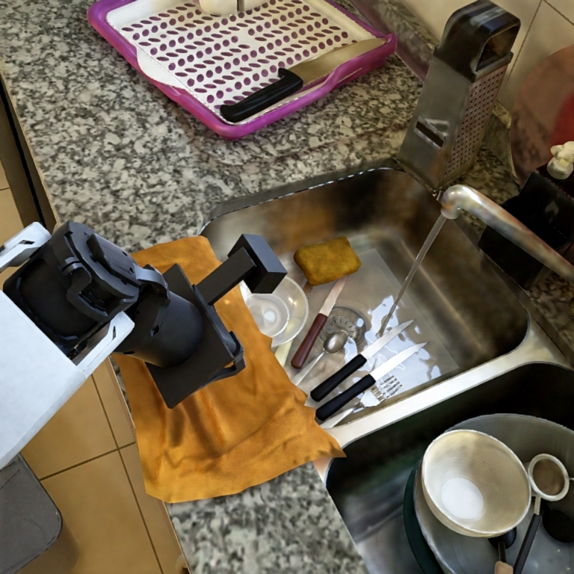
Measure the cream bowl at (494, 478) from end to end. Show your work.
Real size ~ 11.3 cm
Edge pixels: (422, 482), (529, 482)
Size in pixels = 529 - 422 = 107 px
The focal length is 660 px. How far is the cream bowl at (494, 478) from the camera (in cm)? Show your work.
Depth = focal length * real size / size in pixels = 660 * 11.3 / 107 = 69.7 cm
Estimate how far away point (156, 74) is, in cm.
93.9
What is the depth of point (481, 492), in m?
0.707
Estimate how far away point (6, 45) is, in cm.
98.9
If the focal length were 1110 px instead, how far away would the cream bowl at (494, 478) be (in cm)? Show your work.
Depth = focal length * real size / size in pixels = 1110 * 11.3 / 107 = 117.2 cm
